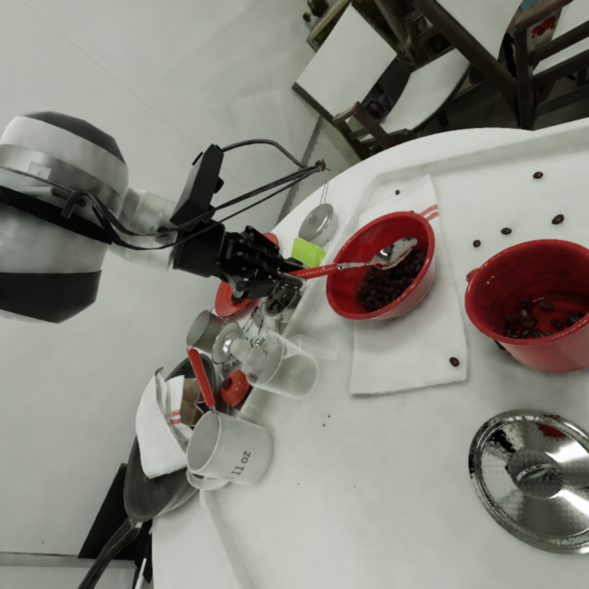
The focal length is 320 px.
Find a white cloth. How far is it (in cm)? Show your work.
Pixel: (156, 445)
Edge pixels: (155, 372), (171, 472)
Size in the image = √((171 - 155)² + (472 - 372)²) = 101 px
Real size ≈ 19.4 cm
Distance = focal length · real size / size in the image = 320 · 19.4 / 101 = 61.5 cm
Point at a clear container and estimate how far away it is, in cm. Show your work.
Pixel: (273, 370)
Edge pixels: (250, 352), (318, 373)
Size in the image = √((318 - 250)² + (373 - 352)²) = 71 px
Real size ≈ 10.8 cm
Distance = focal length · real size / size in the image = 320 · 10.8 / 71 = 48.7 cm
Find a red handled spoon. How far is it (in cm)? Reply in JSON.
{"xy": [392, 258], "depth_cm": 42.6}
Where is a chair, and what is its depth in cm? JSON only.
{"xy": [339, 63], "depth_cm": 149.4}
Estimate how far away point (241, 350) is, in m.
0.567
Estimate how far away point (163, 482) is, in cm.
64.6
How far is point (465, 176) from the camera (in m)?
0.458
